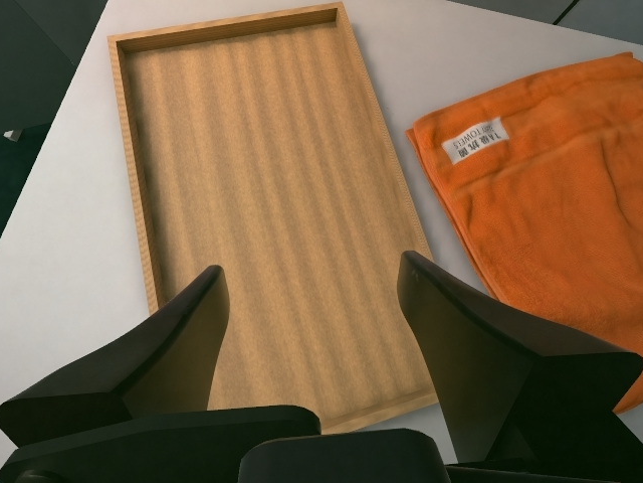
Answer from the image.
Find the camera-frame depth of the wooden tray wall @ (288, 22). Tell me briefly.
0.348 m from the camera.
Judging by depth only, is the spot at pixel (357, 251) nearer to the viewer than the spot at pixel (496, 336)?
no
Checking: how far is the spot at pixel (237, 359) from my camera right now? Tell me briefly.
Approximately 0.270 m.
